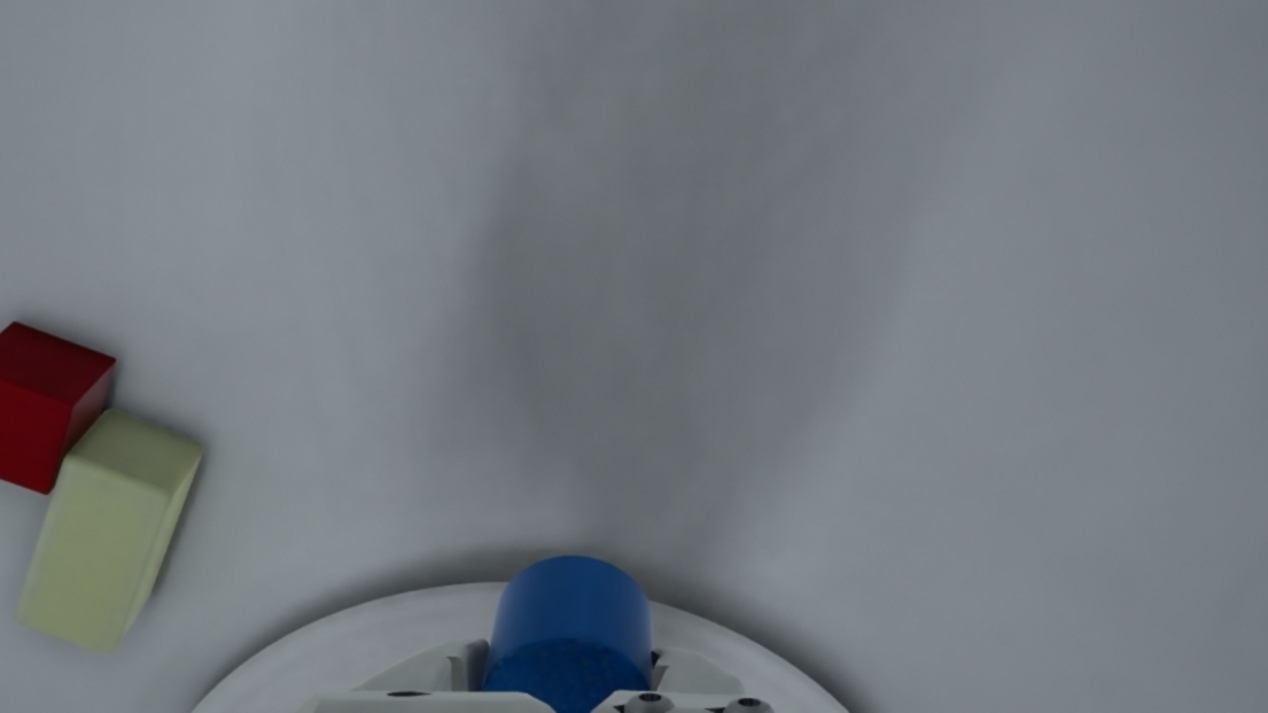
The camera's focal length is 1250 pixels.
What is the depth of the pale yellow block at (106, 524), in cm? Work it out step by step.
Real span ≈ 4.4 cm
Edges: (64, 640), (145, 421)
Span in pixels = √((145 - 64)² + (640 - 421)²) = 233 px
Distance = focal length · real span / span in pixels = 1250 · 4.4 / 233 = 23.6 cm
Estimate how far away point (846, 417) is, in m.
0.240
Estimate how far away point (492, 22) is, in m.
0.212
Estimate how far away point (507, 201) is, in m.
0.224
